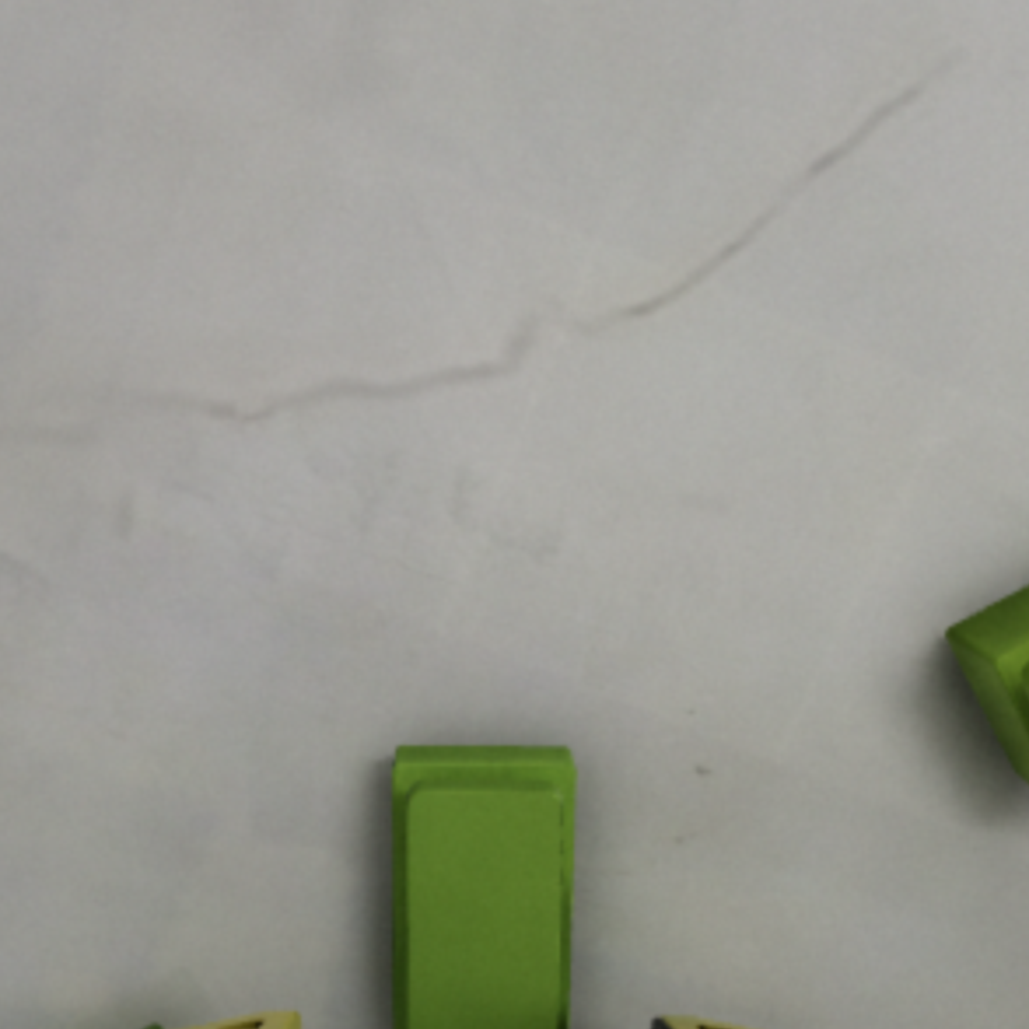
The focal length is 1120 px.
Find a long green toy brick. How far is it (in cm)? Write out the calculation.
Pixel: (453, 967)
Opposite edges: (392, 922), (570, 922)
Size in pixels = 570 - 392 = 178 px
True size ≈ 3.2 cm
Depth = focal length × true size / size in pixels = 1120 × 3.2 / 178 = 20.1 cm
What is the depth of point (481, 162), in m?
0.182
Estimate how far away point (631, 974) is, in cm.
21.0
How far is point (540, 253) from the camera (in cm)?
18.5
